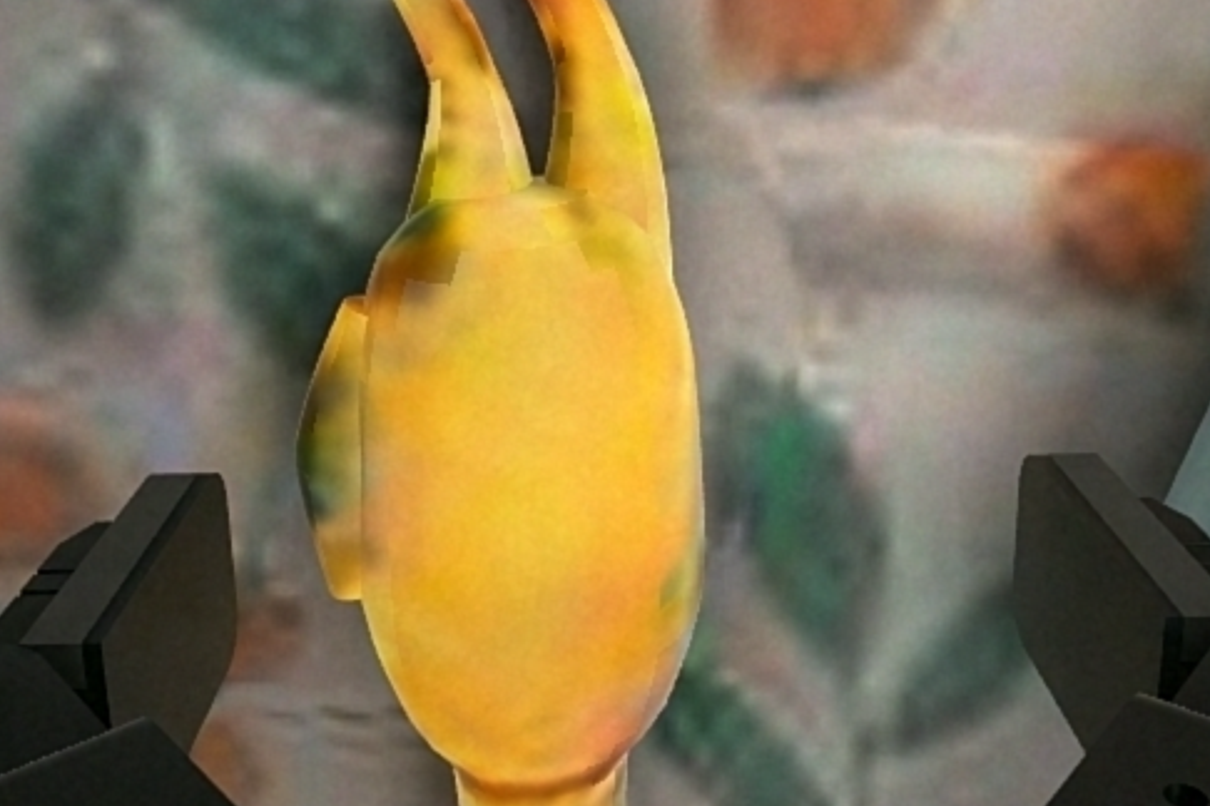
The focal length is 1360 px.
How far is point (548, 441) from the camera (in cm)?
14.2
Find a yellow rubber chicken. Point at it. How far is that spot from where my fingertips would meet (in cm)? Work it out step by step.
Where the fingertips would meet: at (623, 520), depth ~ 15.3 cm
Yellow rubber chicken: at (454, 451), depth ~ 14.3 cm
Forward = object depth - fingertip depth = 14.3 - 15.3 = -1.0 cm
Right of the fingertips ~ -1.8 cm
Down from the fingertips ~ -0.9 cm
Total distance = sqrt(forward**2 + right**2 + down**2) = sqrt((-1.0)**2 + (-1.8)**2 + (-0.9)**2) = 2.2 cm
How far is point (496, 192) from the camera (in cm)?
15.5
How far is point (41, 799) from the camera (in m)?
0.08
